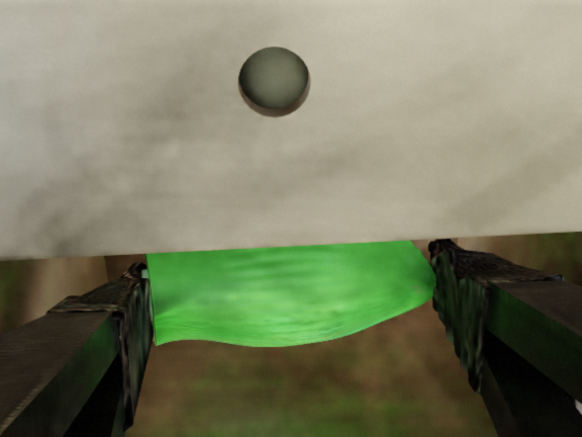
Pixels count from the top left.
* **camera depth of the spot at pixel 38,190:** 3.7 in
* **camera depth of the spot at pixel 75,106:** 3.5 in
* **camera depth of the spot at pixel 260,81:** 3.6 in
* **camera depth of the spot at pixel 388,44:** 3.4 in
* **camera depth of the spot at pixel 184,85:** 3.5 in
* **camera depth of the spot at pixel 272,239:** 3.9 in
* **distance the spot at pixel 184,85 to the spot at pixel 404,140:** 1.1 in
* **sensor-to-spot at pixel 404,140 distance:** 3.7 in
